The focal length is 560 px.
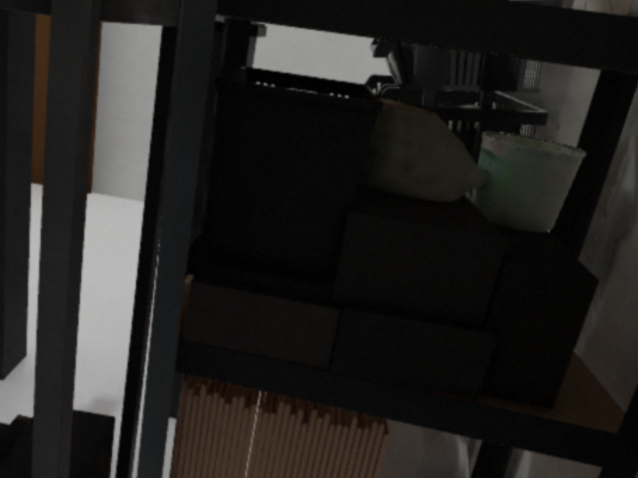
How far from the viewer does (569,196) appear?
96.7 cm

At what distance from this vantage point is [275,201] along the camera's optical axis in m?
0.690

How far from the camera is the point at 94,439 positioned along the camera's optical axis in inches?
40.40

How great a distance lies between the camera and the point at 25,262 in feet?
5.256

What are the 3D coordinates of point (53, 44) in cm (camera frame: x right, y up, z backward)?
(-28.6, 21.1, -56.2)

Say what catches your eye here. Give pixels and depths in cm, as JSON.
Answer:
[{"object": "dark box", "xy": [419, 248], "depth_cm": 69.6}, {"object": "black basket", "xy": [258, 219], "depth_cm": 70.0}]

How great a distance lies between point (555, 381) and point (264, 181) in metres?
0.432

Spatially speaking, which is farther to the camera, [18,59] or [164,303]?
[18,59]

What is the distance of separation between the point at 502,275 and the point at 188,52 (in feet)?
1.469

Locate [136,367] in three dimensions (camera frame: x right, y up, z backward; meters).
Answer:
(-0.391, -0.276, -1.180)

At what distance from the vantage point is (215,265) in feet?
2.328

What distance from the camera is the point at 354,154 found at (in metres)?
0.665

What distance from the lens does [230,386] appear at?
81.7 centimetres

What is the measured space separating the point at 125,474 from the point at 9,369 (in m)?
0.629

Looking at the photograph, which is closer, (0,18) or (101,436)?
(101,436)

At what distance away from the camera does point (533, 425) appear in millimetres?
749

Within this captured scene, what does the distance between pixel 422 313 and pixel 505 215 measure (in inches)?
8.53

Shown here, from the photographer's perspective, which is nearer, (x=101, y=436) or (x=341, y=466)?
(x=341, y=466)
